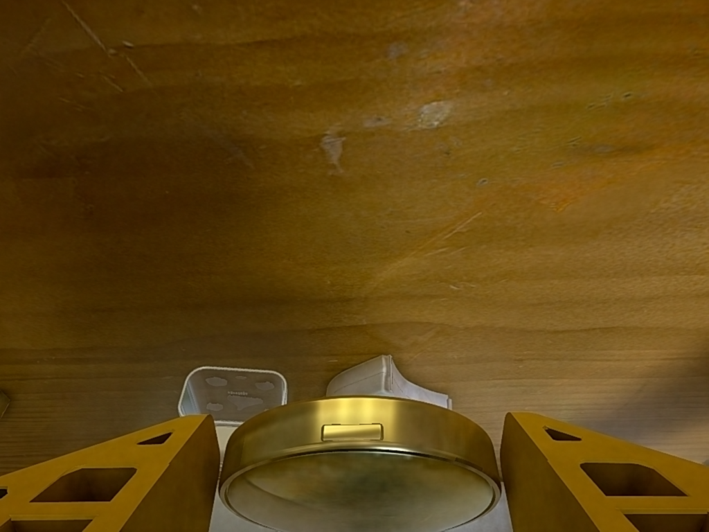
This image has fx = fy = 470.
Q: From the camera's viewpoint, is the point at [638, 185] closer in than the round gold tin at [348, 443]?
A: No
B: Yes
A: A: No
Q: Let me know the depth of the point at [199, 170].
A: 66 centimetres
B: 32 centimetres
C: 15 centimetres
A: C: 15 centimetres
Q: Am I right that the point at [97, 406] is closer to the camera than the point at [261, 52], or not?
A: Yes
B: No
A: B: No
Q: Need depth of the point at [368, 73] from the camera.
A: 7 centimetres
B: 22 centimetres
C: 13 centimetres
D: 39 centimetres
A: C: 13 centimetres
